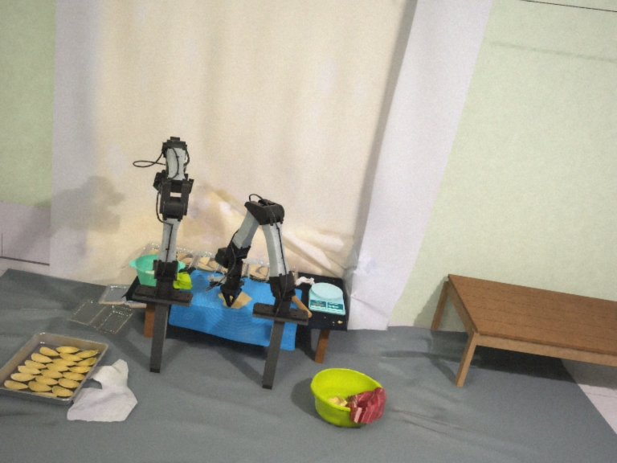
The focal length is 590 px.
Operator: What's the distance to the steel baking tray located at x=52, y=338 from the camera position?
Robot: 7.7 ft
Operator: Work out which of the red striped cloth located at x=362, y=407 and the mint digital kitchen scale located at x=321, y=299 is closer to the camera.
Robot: The red striped cloth
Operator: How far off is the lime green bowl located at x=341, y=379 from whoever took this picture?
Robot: 7.8 ft
